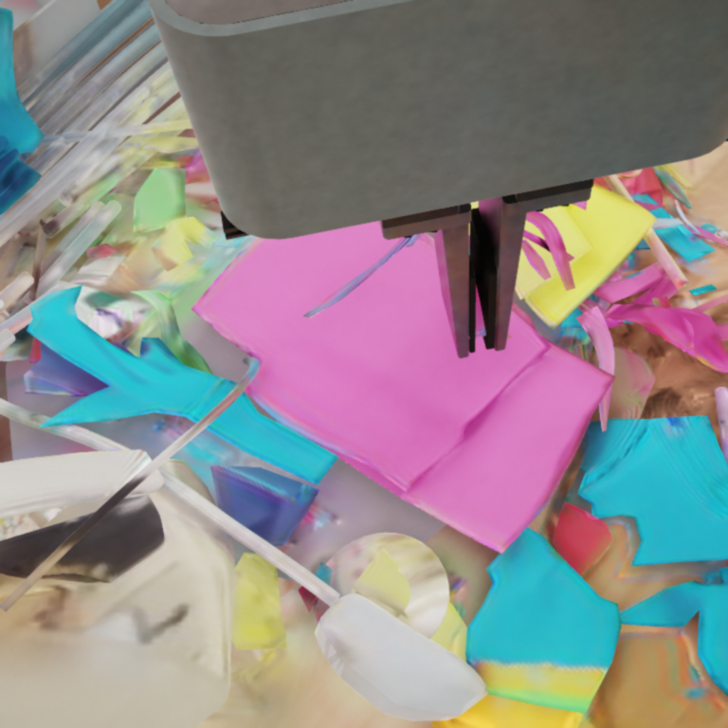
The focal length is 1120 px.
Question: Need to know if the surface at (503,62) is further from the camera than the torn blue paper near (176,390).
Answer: no

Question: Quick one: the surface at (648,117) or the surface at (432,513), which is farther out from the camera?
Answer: the surface at (432,513)

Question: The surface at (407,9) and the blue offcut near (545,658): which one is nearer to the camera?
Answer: the surface at (407,9)

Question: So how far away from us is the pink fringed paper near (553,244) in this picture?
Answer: 436 millimeters

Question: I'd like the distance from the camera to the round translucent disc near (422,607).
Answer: 444 millimeters

